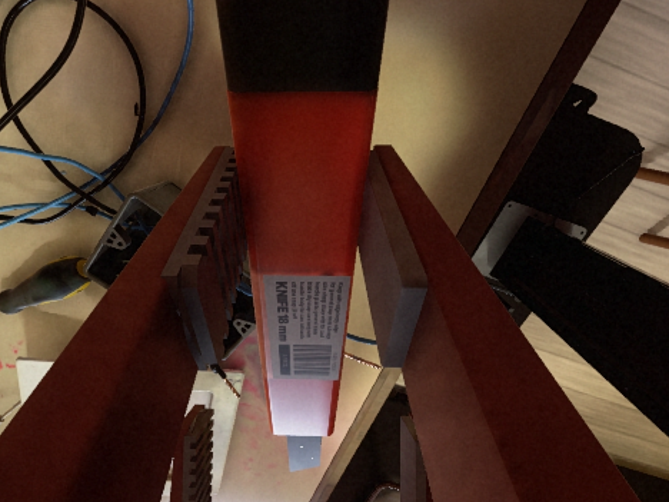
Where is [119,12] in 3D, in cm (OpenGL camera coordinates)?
(-12.4, 13.6, -17.1)

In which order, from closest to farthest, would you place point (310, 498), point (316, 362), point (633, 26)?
point (316, 362), point (310, 498), point (633, 26)

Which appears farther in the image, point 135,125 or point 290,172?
point 135,125

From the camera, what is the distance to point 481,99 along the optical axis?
21.1 centimetres

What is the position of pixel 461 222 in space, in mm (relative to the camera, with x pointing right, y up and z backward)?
(82, 20, -242)

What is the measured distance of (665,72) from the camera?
0.98m

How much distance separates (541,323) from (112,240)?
1.41 meters

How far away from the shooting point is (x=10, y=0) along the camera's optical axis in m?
0.16

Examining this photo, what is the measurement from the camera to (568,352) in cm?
135.2

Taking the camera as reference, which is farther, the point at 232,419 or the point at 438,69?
the point at 232,419

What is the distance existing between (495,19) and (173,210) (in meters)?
0.22

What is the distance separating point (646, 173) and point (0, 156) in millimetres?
1344

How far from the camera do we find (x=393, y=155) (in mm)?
68

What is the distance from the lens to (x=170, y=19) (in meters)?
0.18

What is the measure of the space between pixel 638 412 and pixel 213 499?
1.77m

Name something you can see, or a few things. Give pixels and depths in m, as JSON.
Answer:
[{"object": "red utility knife", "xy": [312, 159], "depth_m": 0.060}]

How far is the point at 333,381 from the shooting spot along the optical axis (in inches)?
4.22

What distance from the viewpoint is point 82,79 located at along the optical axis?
182 millimetres
